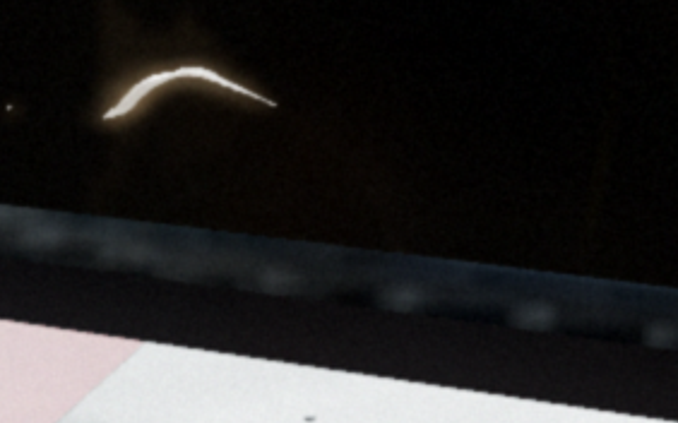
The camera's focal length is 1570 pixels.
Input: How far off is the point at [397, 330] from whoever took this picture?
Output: About 53.6 centimeters.
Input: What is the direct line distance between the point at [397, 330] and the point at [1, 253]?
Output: About 15.2 centimeters.
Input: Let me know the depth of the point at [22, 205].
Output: About 63.0 centimeters.
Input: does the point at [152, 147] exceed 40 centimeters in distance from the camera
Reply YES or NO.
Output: YES.
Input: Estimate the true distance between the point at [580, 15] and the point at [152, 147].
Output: About 17.4 centimeters.
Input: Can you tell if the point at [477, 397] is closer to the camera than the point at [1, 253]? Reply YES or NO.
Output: NO.
